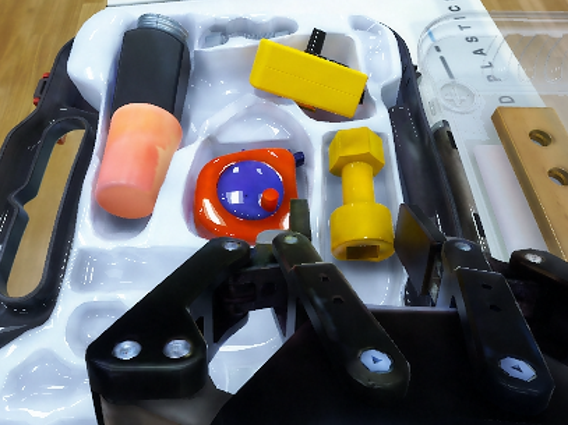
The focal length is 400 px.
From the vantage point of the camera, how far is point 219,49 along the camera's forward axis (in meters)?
0.243

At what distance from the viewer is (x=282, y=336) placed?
0.120 meters

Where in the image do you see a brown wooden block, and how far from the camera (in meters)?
(515,140), 0.261 meters

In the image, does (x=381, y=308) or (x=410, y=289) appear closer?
(x=381, y=308)

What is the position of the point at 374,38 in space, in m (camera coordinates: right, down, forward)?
(0.059, -0.113, 0.259)

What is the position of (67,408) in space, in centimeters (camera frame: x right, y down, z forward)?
(-8.6, 7.9, 15.9)

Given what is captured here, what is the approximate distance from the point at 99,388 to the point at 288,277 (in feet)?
0.169

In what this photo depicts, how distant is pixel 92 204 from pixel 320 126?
0.127 meters

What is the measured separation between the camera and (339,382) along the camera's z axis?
7.7 centimetres

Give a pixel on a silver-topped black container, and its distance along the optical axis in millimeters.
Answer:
[155, 48], 226 millimeters

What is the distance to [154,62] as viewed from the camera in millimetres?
226

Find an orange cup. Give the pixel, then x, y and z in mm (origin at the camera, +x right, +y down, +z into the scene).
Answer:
(126, 187), at (-76, -12, 190)

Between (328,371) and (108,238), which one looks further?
(108,238)

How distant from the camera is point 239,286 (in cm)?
12.3

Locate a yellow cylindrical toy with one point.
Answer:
(369, 233)

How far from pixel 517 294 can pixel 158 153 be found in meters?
0.168

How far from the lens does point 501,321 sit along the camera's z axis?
87mm

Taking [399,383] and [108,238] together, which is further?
[108,238]

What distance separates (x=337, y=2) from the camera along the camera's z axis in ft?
1.147

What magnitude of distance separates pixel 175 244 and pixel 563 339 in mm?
149

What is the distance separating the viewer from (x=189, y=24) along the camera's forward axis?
26.0cm
